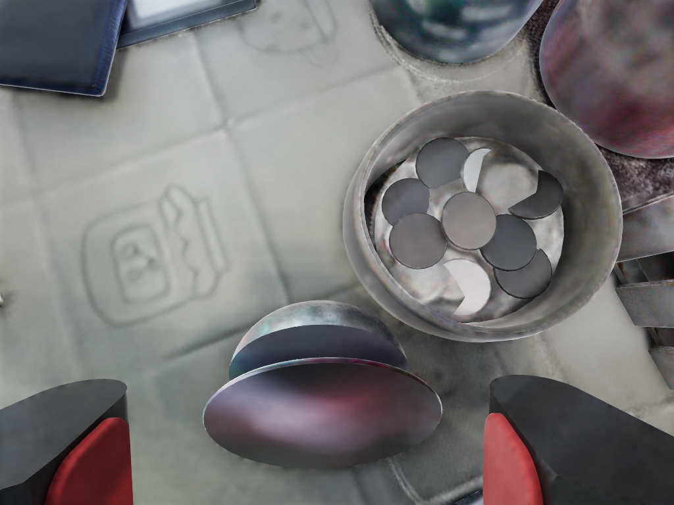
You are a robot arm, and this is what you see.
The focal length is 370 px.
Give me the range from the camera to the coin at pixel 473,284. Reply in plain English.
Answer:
That's 0.147 meters.
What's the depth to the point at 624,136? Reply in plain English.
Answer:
Its depth is about 0.162 meters.
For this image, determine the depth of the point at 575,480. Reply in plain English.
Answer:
0.066 meters.
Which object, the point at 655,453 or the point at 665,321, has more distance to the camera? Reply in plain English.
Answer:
I think the point at 665,321.
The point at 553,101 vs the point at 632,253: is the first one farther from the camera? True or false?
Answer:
true
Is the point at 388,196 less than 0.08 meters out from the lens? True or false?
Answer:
false
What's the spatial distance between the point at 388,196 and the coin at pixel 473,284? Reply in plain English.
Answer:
My estimate is 0.050 meters.
